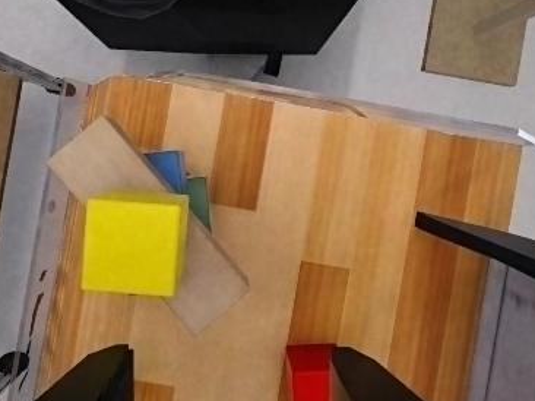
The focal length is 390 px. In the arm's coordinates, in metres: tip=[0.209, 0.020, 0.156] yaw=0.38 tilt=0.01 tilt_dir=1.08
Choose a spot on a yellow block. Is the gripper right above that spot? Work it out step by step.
Yellow block: pixel (146, 234)
Where the gripper would land: (227, 264)
Gap right in the picture ≈ -0.027 m
Gap up in the picture ≈ 0.039 m
Picture right, in the arm's axes = (cos(yaw), sin(yaw)) = (cos(0.38), sin(0.38)) = (0.929, 0.371)
Picture up, in the arm's axes = (-sin(yaw), cos(yaw)) = (-0.371, 0.929)
Move = gap right × picture right + gap up × picture up = -0.027 × (0.929, 0.371) + 0.039 × (-0.371, 0.929) = (-0.040, 0.026) m
Target = tip + move = (0.209, 0.020) + (-0.040, 0.026) = (0.169, 0.046) m
Length of the move = √((-0.040)² + 0.026²) = 0.048 m
Lined up (within 0.02 m)? 0.048 ≥ 0.02, so no
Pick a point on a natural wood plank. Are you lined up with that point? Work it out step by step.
Natural wood plank: pixel (110, 163)
Where the gripper would land: (227, 264)
Gap right in the picture ≈ -0.046 m
Gap up in the picture ≈ 0.060 m
Picture right, in the arm's axes = (cos(yaw), sin(yaw)) = (cos(0.38), sin(0.38)) = (0.929, 0.371)
Picture up, in the arm's axes = (-sin(yaw), cos(yaw)) = (-0.371, 0.929)
Move = gap right × picture right + gap up × picture up = -0.046 × (0.929, 0.371) + 0.060 × (-0.371, 0.929) = (-0.065, 0.039) m
Target = tip + move = (0.209, 0.020) + (-0.065, 0.039) = (0.144, 0.059) m
Length of the move = √((-0.065)² + 0.039²) = 0.076 m
Lined up (within 0.02 m)? 0.076 ≥ 0.02, so no
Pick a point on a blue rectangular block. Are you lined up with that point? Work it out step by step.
Blue rectangular block: pixel (174, 169)
Where the gripper would land: (227, 264)
Gap right in the picture ≈ -0.023 m
Gap up in the picture ≈ 0.058 m
Picture right, in the arm's axes = (cos(yaw), sin(yaw)) = (cos(0.38), sin(0.38)) = (0.929, 0.371)
Picture up, in the arm's axes = (-sin(yaw), cos(yaw)) = (-0.371, 0.929)
Move = gap right × picture right + gap up × picture up = -0.023 × (0.929, 0.371) + 0.058 × (-0.371, 0.929) = (-0.043, 0.045) m
Target = tip + move = (0.209, 0.020) + (-0.043, 0.045) = (0.166, 0.065) m
Length of the move = √((-0.043)² + 0.045²) = 0.062 m
Lined up (within 0.02 m)? 0.062 ≥ 0.02, so no
